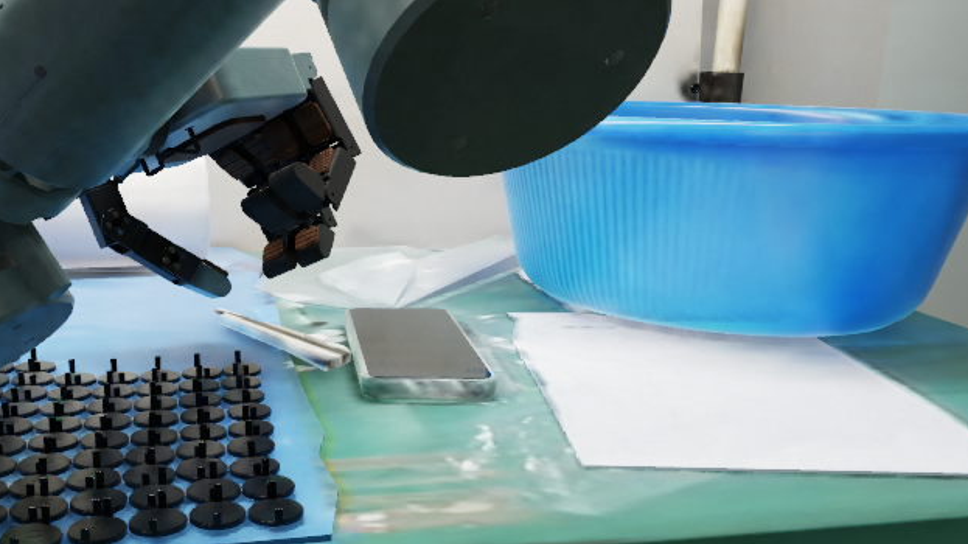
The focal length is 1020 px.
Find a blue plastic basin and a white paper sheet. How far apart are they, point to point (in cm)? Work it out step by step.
Blue plastic basin: at (884, 202), depth ≈ 64.3 cm
White paper sheet: at (741, 418), depth ≈ 54.4 cm
Gap across the image ≈ 17.8 cm
Depth gap = 64.3 - 54.4 = 9.9 cm
Total distance = sqrt(gap across the image^2 + depth gap^2) = sqrt(17.8^2 + 9.9^2) = 20.4 cm
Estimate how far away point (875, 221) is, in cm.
64.8
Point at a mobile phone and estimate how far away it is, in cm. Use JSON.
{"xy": [383, 347], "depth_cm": 61.7}
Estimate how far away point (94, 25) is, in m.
0.303
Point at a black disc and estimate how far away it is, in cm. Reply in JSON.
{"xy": [33, 487], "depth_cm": 41.2}
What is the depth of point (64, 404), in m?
0.517
